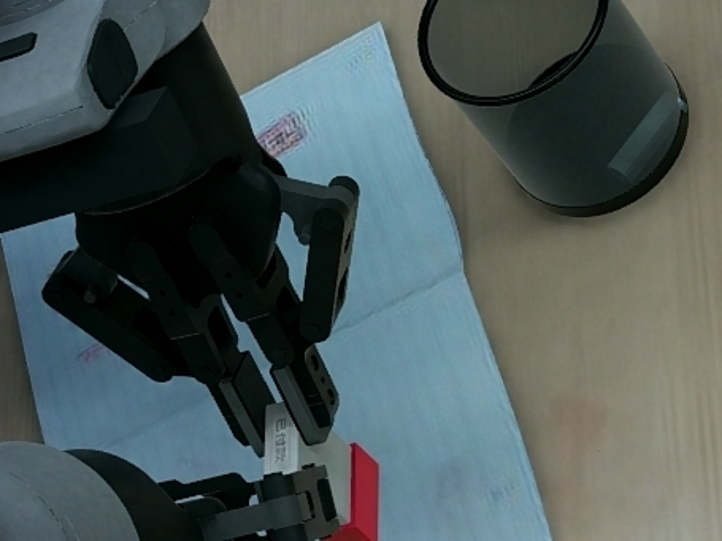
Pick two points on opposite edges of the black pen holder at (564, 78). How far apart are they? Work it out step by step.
True span: about 8.1 cm
Edges: (485, 141), (632, 15)
Span in pixels = sqrt((632 - 485)^2 + (141 - 15)^2) = 194 px
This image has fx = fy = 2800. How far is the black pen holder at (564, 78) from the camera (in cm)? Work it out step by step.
Distance = focal length * true span / span in pixels = 2800 * 8.1 / 194 = 116.9 cm
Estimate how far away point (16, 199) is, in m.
0.96
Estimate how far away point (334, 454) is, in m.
1.10
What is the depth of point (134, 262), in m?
1.03
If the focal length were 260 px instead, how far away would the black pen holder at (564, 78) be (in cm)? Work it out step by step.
Distance = focal length * true span / span in pixels = 260 * 8.1 / 194 = 10.9 cm
